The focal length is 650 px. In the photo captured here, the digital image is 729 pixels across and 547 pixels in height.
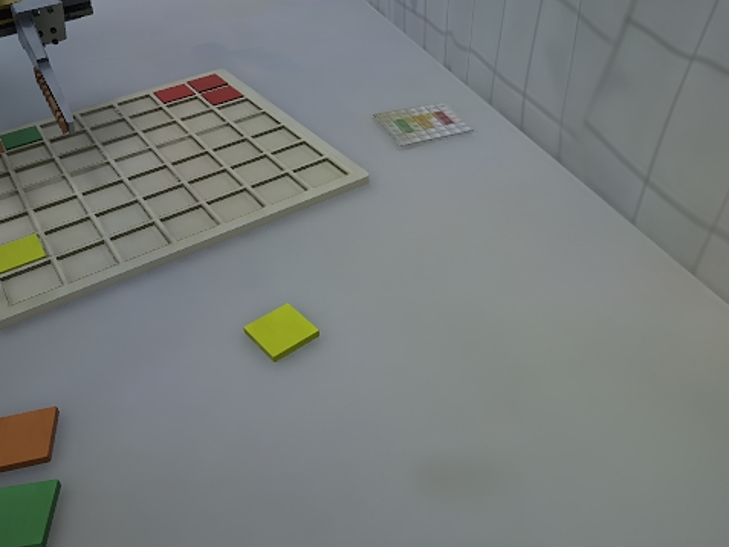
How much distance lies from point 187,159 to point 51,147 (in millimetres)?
101

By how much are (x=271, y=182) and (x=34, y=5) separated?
0.17 metres

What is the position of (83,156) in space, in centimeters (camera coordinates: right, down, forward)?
(-18.9, -7.8, 43.4)

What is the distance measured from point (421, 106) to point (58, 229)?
0.25 metres

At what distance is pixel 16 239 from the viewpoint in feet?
1.18

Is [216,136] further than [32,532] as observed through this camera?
Yes

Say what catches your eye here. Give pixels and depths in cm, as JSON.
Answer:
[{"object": "small pattern card", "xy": [408, 122], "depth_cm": 44.6}, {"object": "cream grid board", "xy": [225, 171], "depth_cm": 40.7}, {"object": "yellow square tile", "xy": [283, 323], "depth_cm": 29.5}]

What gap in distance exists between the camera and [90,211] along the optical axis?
14.79 inches

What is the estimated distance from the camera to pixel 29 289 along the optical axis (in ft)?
1.07

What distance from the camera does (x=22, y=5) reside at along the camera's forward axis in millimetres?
370

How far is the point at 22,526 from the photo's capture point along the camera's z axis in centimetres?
22.4

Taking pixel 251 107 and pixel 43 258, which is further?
pixel 251 107

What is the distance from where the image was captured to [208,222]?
364mm

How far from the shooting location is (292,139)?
1.429 ft

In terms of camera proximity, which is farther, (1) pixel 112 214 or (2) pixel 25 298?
(1) pixel 112 214

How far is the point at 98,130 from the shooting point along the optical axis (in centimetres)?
46.4

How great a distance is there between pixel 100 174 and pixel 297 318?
199mm

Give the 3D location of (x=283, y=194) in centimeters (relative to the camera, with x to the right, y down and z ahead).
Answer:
(-4.8, -4.6, 38.2)
